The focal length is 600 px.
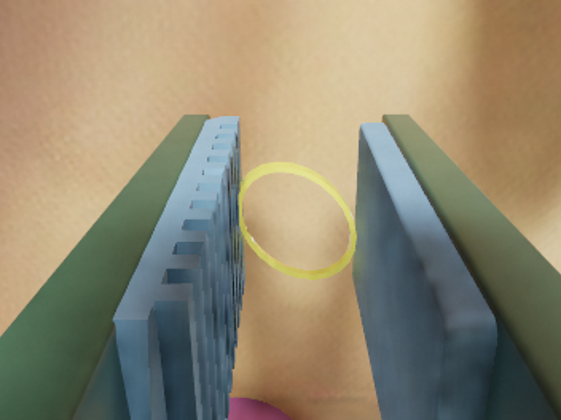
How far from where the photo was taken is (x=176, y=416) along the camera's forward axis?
0.130 ft

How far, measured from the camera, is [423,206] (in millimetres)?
51

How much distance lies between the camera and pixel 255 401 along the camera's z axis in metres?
0.15

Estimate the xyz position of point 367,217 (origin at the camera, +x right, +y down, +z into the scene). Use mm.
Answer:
(10, 1, 69)

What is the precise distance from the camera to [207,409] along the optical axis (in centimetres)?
4.5

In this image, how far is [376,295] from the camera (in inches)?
2.42

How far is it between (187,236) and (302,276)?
3.8cm

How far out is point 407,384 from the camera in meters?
0.05

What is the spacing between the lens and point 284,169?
7.5cm

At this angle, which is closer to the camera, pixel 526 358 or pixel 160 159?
pixel 526 358

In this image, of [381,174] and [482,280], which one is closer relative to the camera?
[482,280]

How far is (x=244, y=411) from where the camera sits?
15.1 cm

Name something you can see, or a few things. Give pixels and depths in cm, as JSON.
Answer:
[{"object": "yellow rubber band", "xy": [314, 276], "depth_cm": 8.1}]

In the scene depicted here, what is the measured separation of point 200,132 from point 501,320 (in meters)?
0.04

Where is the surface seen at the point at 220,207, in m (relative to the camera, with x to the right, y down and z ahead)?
(-0.005, 0.000, 0.055)

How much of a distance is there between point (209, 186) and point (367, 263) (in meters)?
0.02

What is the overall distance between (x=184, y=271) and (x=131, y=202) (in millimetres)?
13
